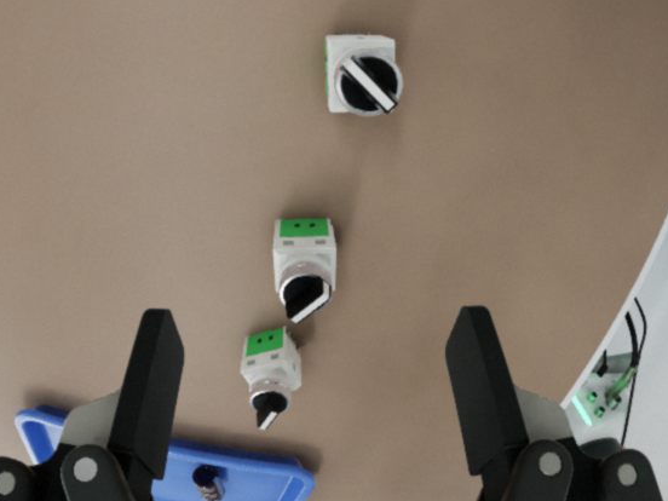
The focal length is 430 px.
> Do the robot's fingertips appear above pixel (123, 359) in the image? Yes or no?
Yes.
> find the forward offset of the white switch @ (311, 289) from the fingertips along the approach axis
0.072 metres in the pointing direction.
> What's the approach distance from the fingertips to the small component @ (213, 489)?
Roughly 0.052 metres ahead of the tips.
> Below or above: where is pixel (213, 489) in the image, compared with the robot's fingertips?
In the image, pixel (213, 489) is below the robot's fingertips.
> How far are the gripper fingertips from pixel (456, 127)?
approx 0.173 metres
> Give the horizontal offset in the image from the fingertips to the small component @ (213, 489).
0.101 metres left to line up with the small component @ (213, 489).
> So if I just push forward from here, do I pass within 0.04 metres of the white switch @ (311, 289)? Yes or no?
no
